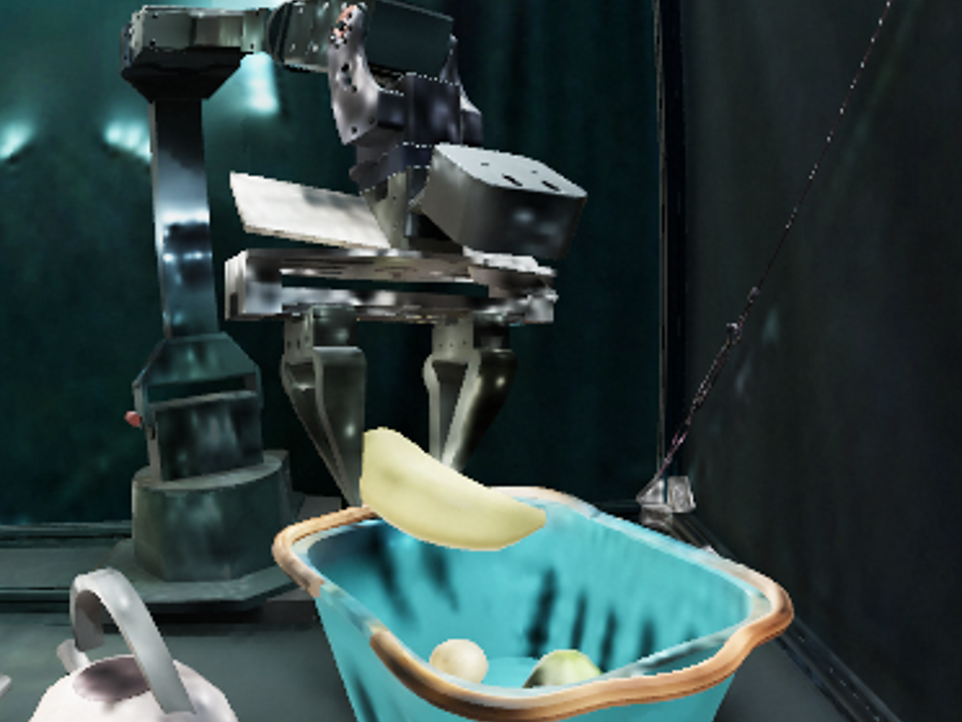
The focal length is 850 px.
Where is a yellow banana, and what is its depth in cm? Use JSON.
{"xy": [425, 505], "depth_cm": 34.0}
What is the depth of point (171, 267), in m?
0.63
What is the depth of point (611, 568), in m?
0.51
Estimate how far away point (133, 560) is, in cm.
68.2
